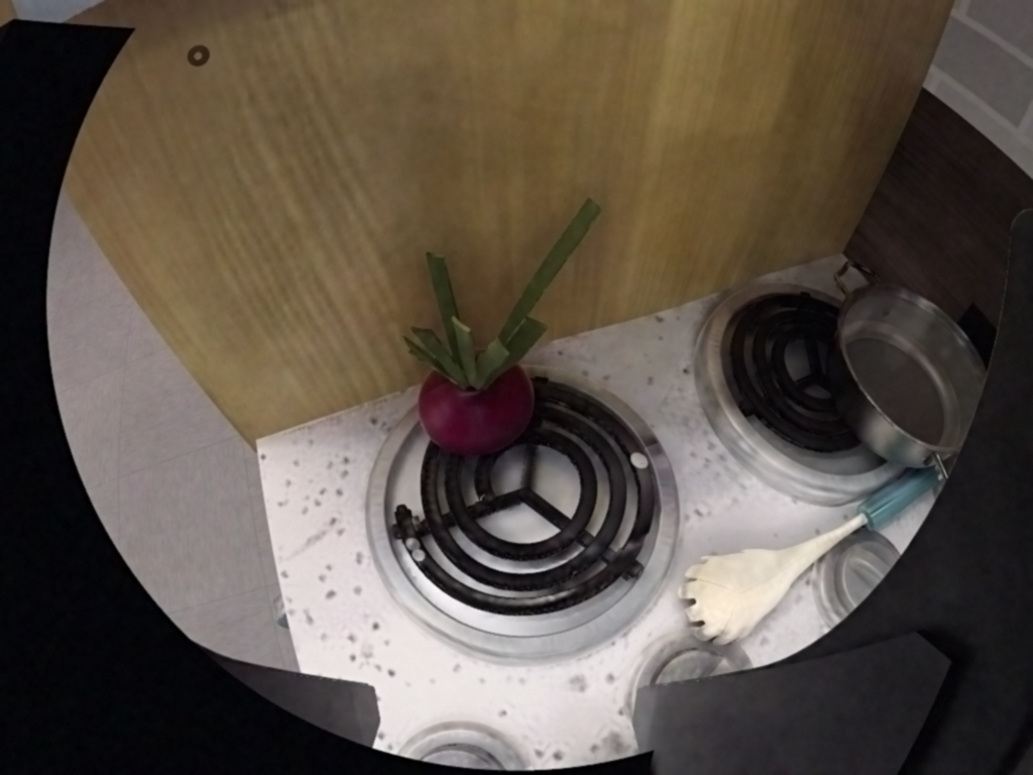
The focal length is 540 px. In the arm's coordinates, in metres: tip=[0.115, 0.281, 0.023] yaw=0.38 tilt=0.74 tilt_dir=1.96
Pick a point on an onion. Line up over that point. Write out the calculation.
Onion: at (469, 395)
Where the gripper would land: (511, 704)
Error right in the image ≈ -0.015 m
Error up in the image ≈ 0.113 m
Image right, in the arm's axes = (cos(yaw), sin(yaw)) = (cos(0.38), sin(0.38)) = (0.929, 0.371)
Image up, in the arm's axes = (-sin(yaw), cos(yaw)) = (-0.371, 0.929)
Move = error right * image right + error up * image up = -0.015 * (0.929, 0.371) + 0.113 * (-0.371, 0.929) = (-0.056, 0.099) m
Goal = tip + move = (0.115, 0.281) + (-0.056, 0.099) = (0.059, 0.380) m
Distance to move = sqrt((-0.056)^2 + 0.099^2) = 0.114 m
Lined up before the move (within 0.02 m)? 0.114 >= 0.02, so no
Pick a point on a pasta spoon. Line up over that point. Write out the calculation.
Pasta spoon: at (741, 604)
Where the gripper would land: (511, 704)
Error right in the image ≈ 0.087 m
Error up in the image ≈ 0.031 m
Image right, in the arm's axes = (cos(yaw), sin(yaw)) = (cos(0.38), sin(0.38)) = (0.929, 0.371)
Image up, in the arm's axes = (-sin(yaw), cos(yaw)) = (-0.371, 0.929)
Move = error right * image right + error up * image up = 0.087 * (0.929, 0.371) + 0.031 * (-0.371, 0.929) = (0.069, 0.061) m
Goal = tip + move = (0.115, 0.281) + (0.069, 0.061) = (0.184, 0.342) m
Distance to move = sqrt(0.069^2 + 0.061^2) = 0.092 m
Lined up before the move (within 0.02 m)? 0.092 >= 0.02, so no
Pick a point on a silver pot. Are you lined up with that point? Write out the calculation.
Silver pot: at (935, 380)
Where the gripper would land: (511, 704)
Error right in the image ≈ 0.237 m
Error up in the image ≈ 0.134 m
Image right, in the arm's axes = (cos(yaw), sin(yaw)) = (cos(0.38), sin(0.38)) = (0.929, 0.371)
Image up, in the arm's axes = (-sin(yaw), cos(yaw)) = (-0.371, 0.929)
Move = error right * image right + error up * image up = 0.237 * (0.929, 0.371) + 0.134 * (-0.371, 0.929) = (0.170, 0.212) m
Goal = tip + move = (0.115, 0.281) + (0.170, 0.212) = (0.285, 0.493) m
Distance to move = sqrt(0.170^2 + 0.212^2) = 0.272 m
Lined up (within 0.02 m)? 0.272 >= 0.02, so no
